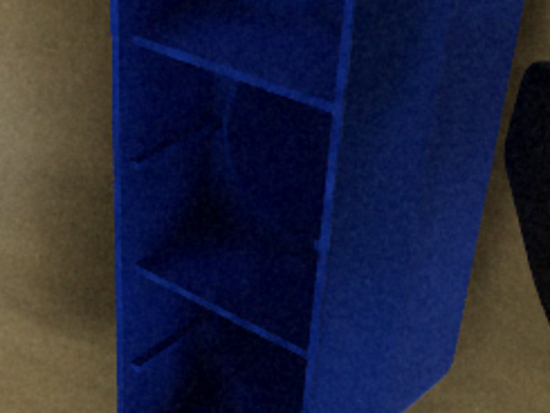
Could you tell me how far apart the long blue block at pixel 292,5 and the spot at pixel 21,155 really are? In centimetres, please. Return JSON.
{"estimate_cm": 5.2}
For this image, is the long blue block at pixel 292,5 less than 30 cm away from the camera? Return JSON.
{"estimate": true}
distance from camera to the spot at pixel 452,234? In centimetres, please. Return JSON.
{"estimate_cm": 15.5}
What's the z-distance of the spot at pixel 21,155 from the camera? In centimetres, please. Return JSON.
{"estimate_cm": 16.8}
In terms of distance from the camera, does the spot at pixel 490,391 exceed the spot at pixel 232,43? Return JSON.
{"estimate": true}
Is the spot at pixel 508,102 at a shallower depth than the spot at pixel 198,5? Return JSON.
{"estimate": false}
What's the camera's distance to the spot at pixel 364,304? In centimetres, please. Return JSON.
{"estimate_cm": 13.7}
